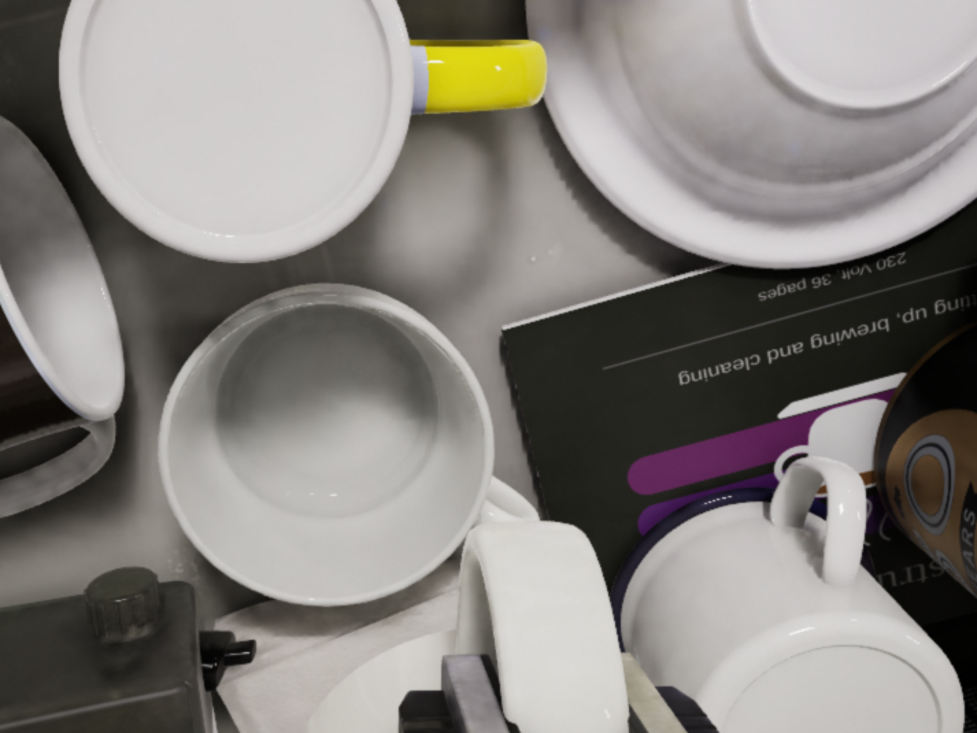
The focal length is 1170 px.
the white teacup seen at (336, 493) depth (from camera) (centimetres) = 39.6
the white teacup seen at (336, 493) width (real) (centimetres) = 9.7
